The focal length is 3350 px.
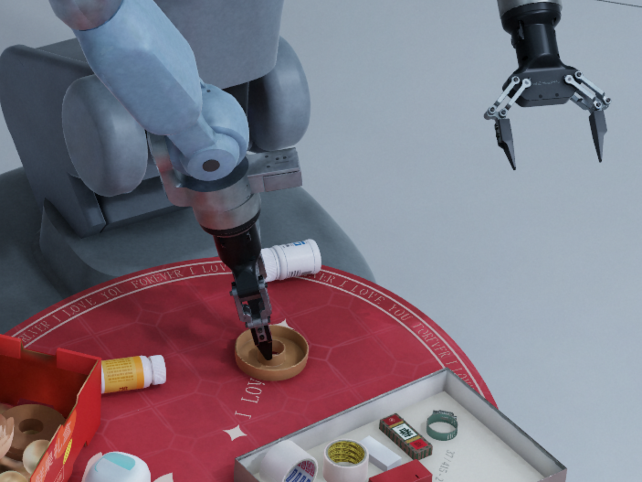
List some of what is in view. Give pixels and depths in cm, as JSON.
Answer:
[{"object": "large white tape roll", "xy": [296, 464], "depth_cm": 355.6}, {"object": "small red block", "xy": [419, 477], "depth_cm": 360.0}]

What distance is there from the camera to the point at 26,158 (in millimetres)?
4184

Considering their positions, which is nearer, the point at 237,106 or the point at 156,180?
the point at 237,106

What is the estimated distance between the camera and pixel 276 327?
3802 millimetres

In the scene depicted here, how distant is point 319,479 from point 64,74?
2.181 feet

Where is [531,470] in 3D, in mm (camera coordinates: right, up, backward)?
(229, -249, -3641)

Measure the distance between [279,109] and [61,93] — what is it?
0.900 feet

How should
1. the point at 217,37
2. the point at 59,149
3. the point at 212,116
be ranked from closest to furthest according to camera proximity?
the point at 212,116 → the point at 217,37 → the point at 59,149

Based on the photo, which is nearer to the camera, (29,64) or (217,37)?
(217,37)

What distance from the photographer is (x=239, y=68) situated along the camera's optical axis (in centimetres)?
383.2

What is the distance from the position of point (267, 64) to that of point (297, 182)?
0.284 m

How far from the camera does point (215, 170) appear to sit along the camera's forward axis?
356.0cm

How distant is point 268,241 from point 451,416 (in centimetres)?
60.3

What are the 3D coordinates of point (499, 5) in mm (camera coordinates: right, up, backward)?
(209, 275, -3930)

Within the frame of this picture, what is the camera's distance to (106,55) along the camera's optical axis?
3394mm

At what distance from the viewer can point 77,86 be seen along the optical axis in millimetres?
3887

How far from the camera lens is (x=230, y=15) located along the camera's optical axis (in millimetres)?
3774

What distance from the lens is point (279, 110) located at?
12.925 ft
